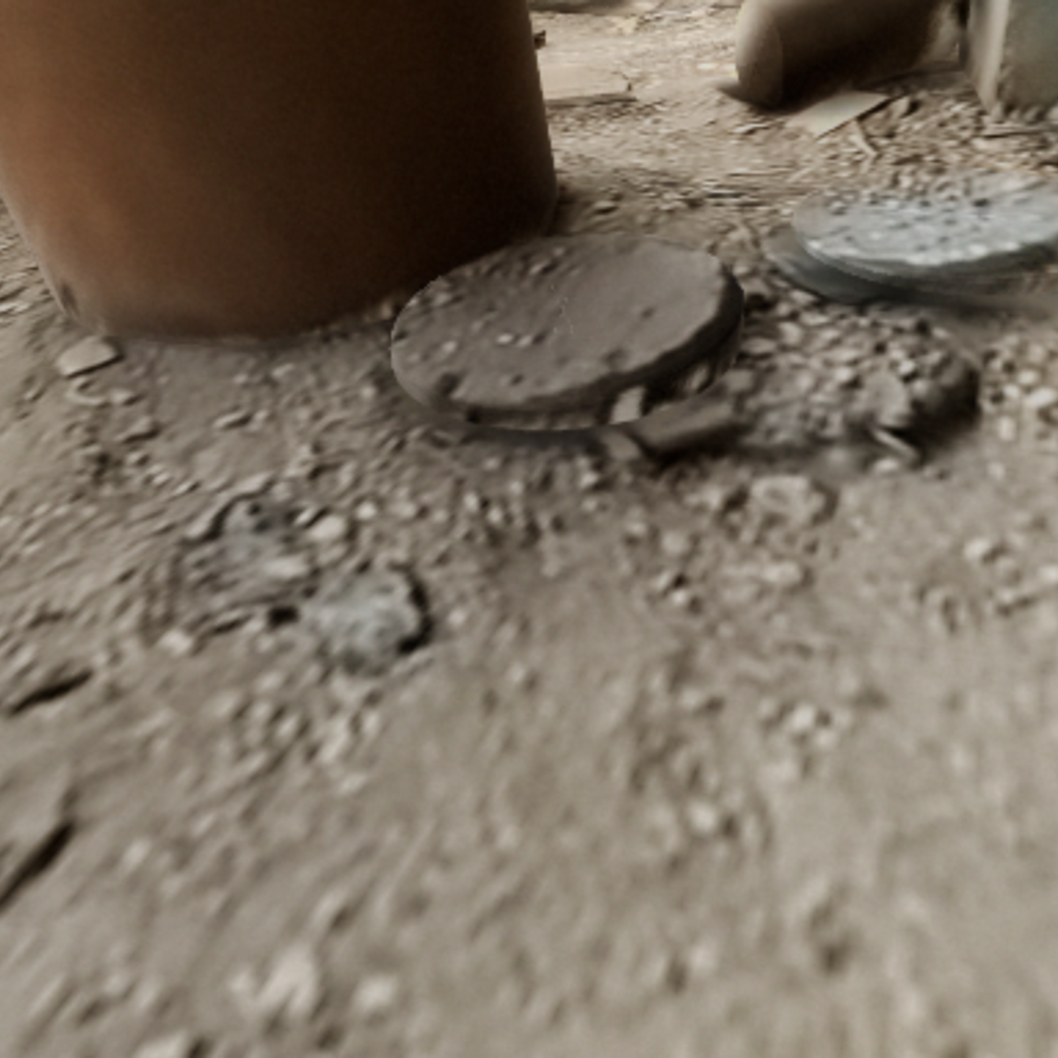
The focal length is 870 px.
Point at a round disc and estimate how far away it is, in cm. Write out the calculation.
Position in the image: (599, 326)
Edges: (391, 330), (741, 330)
Apparent size = 741 − 391 = 350 px
Actual size ≈ 8.4 cm
Depth = focal length × actual size ÷ apparent size = 870 × 8.4 ÷ 350 = 20.9 cm
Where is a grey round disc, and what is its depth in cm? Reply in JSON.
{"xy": [973, 254], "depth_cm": 21.0}
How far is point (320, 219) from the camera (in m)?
0.219
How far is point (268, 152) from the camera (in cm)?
20.7
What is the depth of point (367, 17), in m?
0.202
